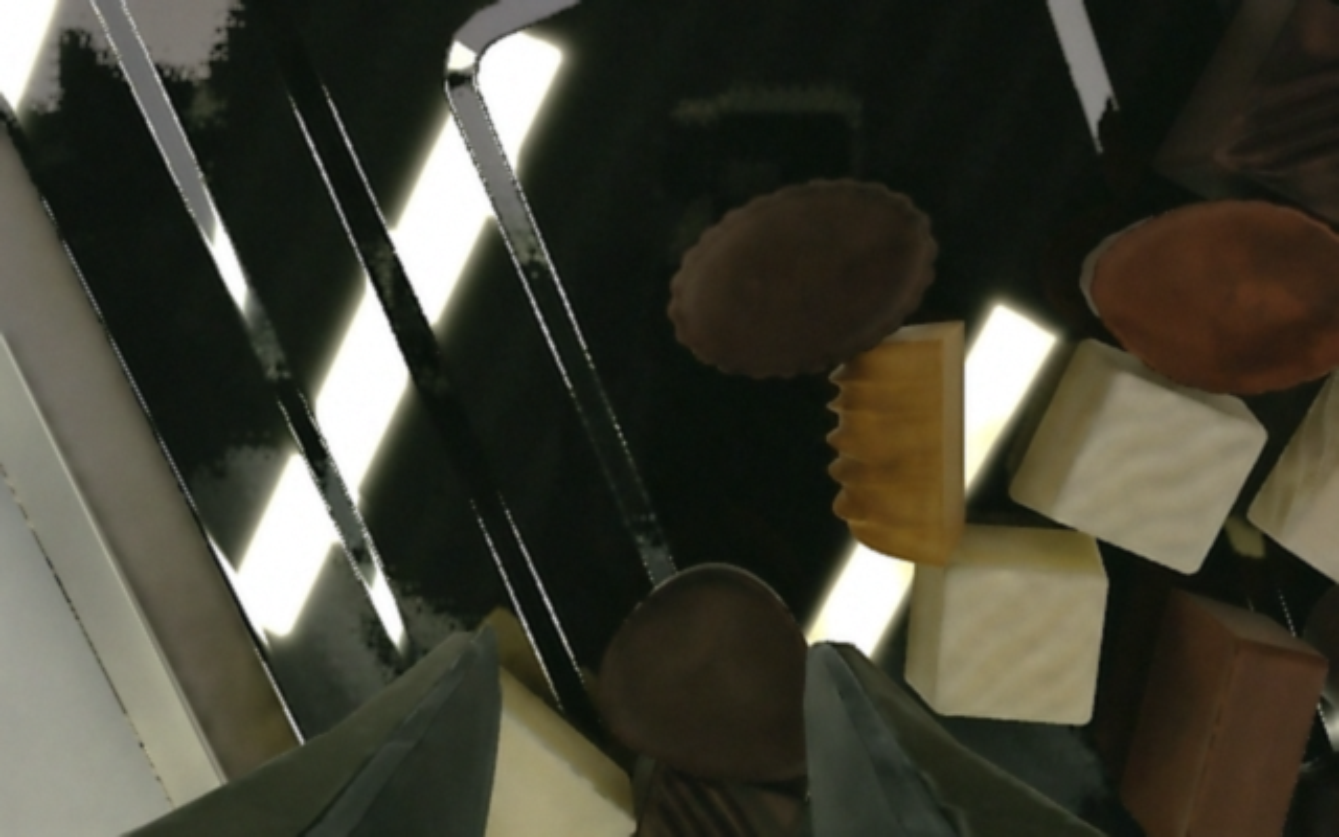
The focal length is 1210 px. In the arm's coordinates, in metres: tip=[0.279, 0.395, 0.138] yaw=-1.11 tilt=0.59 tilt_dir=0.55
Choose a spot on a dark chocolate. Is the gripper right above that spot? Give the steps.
Dark chocolate: at (718, 662)
Spot straight below the gripper: (676, 515)
Error right in the image ≈ 0.007 m
Error up in the image ≈ -0.017 m
Image right, in the arm's axes = (cos(yaw), sin(yaw)) = (cos(-1.11), sin(-1.11)) = (0.445, -0.896)
Image up, in the arm's axes = (-sin(yaw), cos(yaw)) = (0.896, 0.445)
Move = error right × image right + error up × image up = 0.007 × (0.445, -0.896) + (-0.017) × (0.896, 0.445) = (-0.012, -0.014) m
New position = tip + move = (0.279, 0.395) + (-0.012, -0.014) = (0.267, 0.381) m
Distance to move = √((-0.012)² + (-0.014)²) = 0.018 m
Lined up (within 0.02 m)? 0.018 < 0.02, so yes
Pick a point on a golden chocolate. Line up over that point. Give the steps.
Golden chocolate: at (909, 513)
Spot straight below the gripper: (676, 515)
Error right in the image ≈ 0.033 m
Error up in the image ≈ 0.007 m
Image right, in the arm's axes = (cos(yaw), sin(yaw)) = (cos(-1.11), sin(-1.11)) = (0.445, -0.896)
Image up, in the arm's axes = (-sin(yaw), cos(yaw)) = (0.896, 0.445)
Move = error right × image right + error up × image up = 0.033 × (0.445, -0.896) + 0.007 × (0.896, 0.445) = (0.021, -0.026) m
New position = tip + move = (0.279, 0.395) + (0.021, -0.026) = (0.300, 0.369) m
Distance to move = √(0.021² + (-0.026)²) = 0.033 m
Already lined up (within 0.02 m)? 0.033 ≥ 0.02, so no
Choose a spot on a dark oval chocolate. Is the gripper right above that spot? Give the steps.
Dark oval chocolate: at (852, 260)
Spot straight below the gripper: (676, 515)
Error right in the image ≈ 0.024 m
Error up in the image ≈ 0.042 m
Image right, in the arm's axes = (cos(yaw), sin(yaw)) = (cos(-1.11), sin(-1.11)) = (0.445, -0.896)
Image up, in the arm's axes = (-sin(yaw), cos(yaw)) = (0.896, 0.445)
Move = error right × image right + error up × image up = 0.024 × (0.445, -0.896) + 0.042 × (0.896, 0.445) = (0.048, -0.003) m
New position = tip + move = (0.279, 0.395) + (0.048, -0.003) = (0.327, 0.392) m
Distance to move = √(0.048² + (-0.003)²) = 0.048 m
Lined up (within 0.02 m)? 0.048 ≥ 0.02, so no
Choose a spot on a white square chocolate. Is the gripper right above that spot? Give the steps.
White square chocolate: at (984, 658)
Spot straight below the gripper: (676, 515)
Error right in the image ≈ 0.045 m
Error up in the image ≈ -0.015 m
Image right, in the arm's axes = (cos(yaw), sin(yaw)) = (cos(-1.11), sin(-1.11)) = (0.445, -0.896)
Image up, in the arm's axes = (-sin(yaw), cos(yaw)) = (0.896, 0.445)
Move = error right × image right + error up × image up = 0.045 × (0.445, -0.896) + (-0.015) × (0.896, 0.445) = (0.007, -0.047) m
New position = tip + move = (0.279, 0.395) + (0.007, -0.047) = (0.286, 0.348) m
Distance to move = √(0.007² + (-0.047)²) = 0.048 m
Lined up (within 0.02 m)? 0.048 ≥ 0.02, so no
